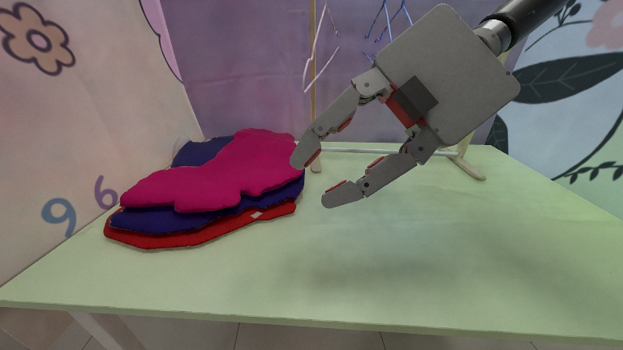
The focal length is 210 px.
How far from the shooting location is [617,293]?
28.8 centimetres

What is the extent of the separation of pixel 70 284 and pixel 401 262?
481mm

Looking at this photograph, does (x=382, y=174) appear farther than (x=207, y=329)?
No

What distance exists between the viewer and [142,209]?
398 mm

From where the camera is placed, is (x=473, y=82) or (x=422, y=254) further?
(x=422, y=254)

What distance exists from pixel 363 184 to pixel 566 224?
453mm

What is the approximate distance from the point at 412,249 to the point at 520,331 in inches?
5.58

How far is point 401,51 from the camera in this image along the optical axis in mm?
256

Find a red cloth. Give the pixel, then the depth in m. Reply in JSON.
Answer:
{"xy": [216, 229], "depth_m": 0.378}

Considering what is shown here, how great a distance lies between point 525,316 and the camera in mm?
263

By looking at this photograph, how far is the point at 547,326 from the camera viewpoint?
253mm

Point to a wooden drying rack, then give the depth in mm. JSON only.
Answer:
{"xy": [466, 168], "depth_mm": 577}

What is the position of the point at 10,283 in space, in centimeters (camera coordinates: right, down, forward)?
(-42.5, 15.3, 30.1)

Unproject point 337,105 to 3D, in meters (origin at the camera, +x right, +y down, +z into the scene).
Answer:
(0.031, -0.085, 0.260)

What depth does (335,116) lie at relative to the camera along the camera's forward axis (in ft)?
0.853

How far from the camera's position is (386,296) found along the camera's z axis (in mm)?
284

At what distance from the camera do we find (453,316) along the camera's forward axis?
26.3 cm

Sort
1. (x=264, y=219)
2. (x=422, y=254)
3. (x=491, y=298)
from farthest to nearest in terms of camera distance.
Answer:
1. (x=264, y=219)
2. (x=422, y=254)
3. (x=491, y=298)

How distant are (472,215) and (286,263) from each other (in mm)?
376
